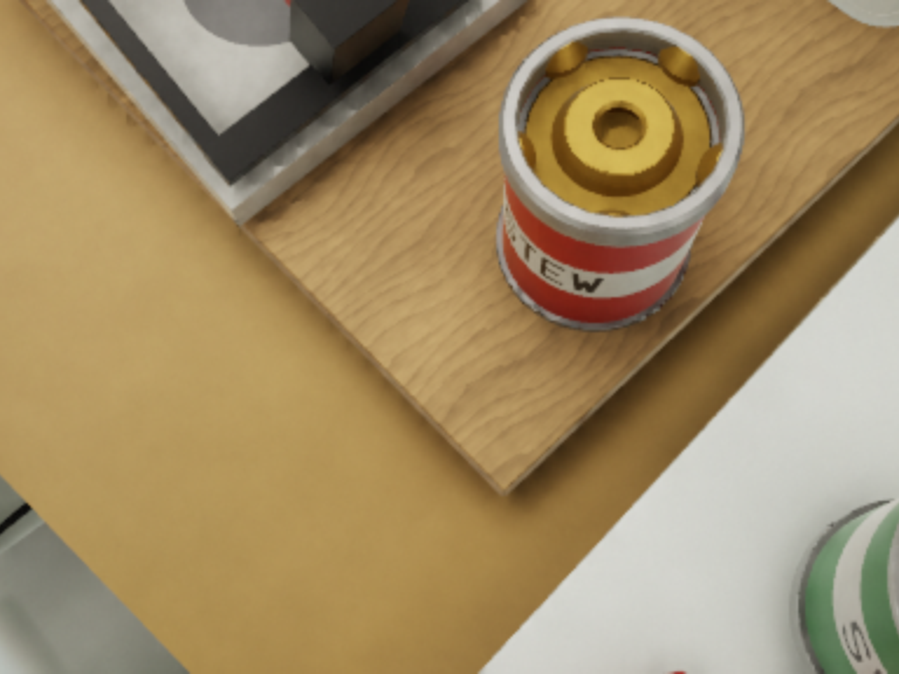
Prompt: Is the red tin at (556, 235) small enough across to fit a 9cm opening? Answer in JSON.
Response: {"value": true}

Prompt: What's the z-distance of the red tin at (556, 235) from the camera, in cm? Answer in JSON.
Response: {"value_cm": 26.4}

